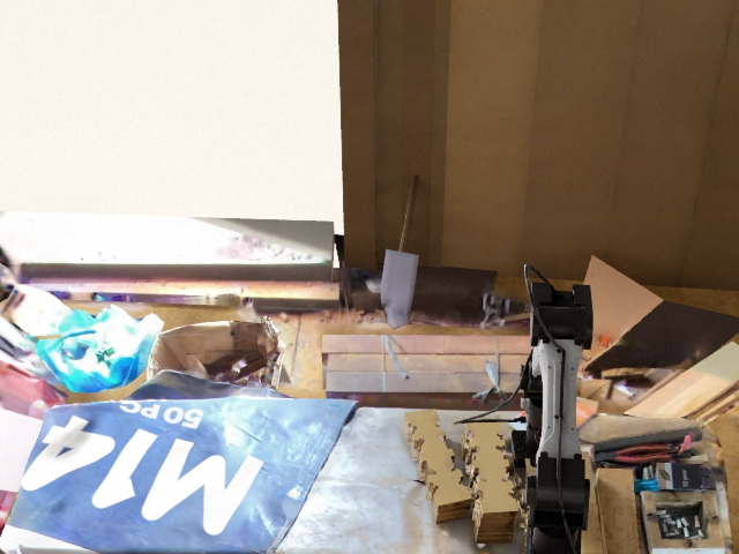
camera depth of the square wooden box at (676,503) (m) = 2.56
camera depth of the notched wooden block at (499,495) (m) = 2.50
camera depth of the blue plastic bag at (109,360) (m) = 2.97
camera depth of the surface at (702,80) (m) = 2.98
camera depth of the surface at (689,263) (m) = 3.32
